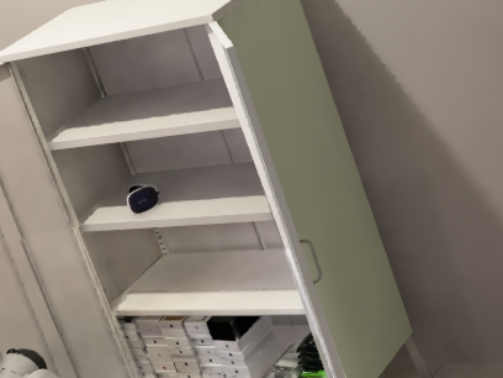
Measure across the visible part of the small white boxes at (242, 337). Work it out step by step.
True size: about 17.7 cm
Endpoints: (219, 350), (269, 323)
Size in the image = sqrt((269 - 219)^2 + (350 - 323)^2) = 57 px
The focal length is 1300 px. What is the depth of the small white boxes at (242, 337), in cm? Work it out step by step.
Depth = focal length * true size / size in the image = 1300 * 17.7 / 57 = 403.7 cm
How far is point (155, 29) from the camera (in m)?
3.385
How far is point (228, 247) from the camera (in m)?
4.105
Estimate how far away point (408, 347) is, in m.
3.823
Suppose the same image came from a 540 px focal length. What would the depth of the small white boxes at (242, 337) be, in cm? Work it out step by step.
Depth = focal length * true size / size in the image = 540 * 17.7 / 57 = 167.7 cm
